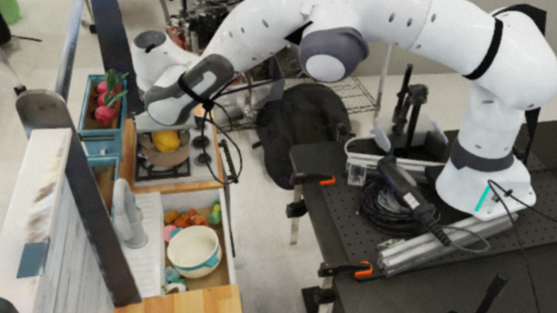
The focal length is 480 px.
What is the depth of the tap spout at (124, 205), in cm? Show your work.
Real size ≈ 12.5 cm
Edges: (124, 178), (126, 240)
Size in pixels = √((126 - 124)² + (240 - 178)²) = 62 px
Depth = focal length × real size / size in pixels = 480 × 12.5 / 62 = 96.8 cm
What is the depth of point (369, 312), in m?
0.885
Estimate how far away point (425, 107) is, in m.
2.740
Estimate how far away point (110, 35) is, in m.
1.264
